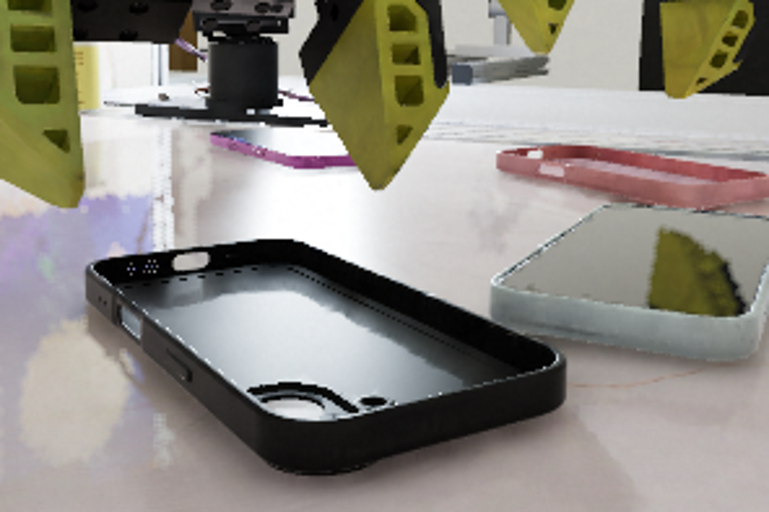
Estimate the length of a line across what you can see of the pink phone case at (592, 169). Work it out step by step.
Real size ≈ 15.2 cm
Edges: (496, 154), (765, 197)
Size in pixels = √((765 - 496)² + (197 - 154)²) = 272 px
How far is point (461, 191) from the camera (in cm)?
48.3
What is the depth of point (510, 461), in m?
0.182
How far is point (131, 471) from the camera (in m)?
0.175
